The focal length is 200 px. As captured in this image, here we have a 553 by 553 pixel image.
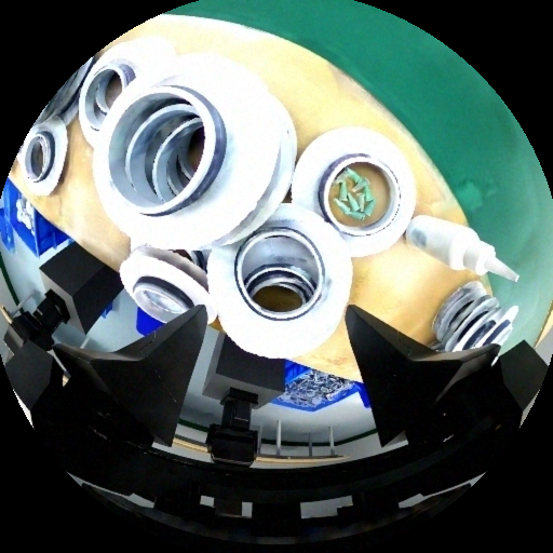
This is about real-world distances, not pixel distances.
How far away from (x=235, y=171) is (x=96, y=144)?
9.5 cm

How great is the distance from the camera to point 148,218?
0.294ft

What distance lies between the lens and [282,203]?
14.6 centimetres

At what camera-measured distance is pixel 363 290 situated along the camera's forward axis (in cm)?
19.5

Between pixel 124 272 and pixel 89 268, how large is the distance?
11.73 inches

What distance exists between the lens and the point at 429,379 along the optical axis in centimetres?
4.1

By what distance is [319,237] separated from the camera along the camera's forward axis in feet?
0.480

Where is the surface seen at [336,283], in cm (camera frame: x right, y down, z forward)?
(4.6, 0.5, 14.7)

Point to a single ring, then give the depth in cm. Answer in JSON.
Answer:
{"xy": [306, 192], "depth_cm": 14.2}

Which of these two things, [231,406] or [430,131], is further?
[231,406]

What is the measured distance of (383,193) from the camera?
0.140m

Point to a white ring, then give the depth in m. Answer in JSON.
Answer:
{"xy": [156, 277], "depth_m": 0.150}

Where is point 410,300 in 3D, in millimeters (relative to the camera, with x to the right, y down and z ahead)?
(165, 30, 203)

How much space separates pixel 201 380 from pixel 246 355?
66.50 inches

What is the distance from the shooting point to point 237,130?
69 mm

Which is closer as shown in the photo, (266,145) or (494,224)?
(266,145)

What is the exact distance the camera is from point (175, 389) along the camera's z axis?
0.067 metres
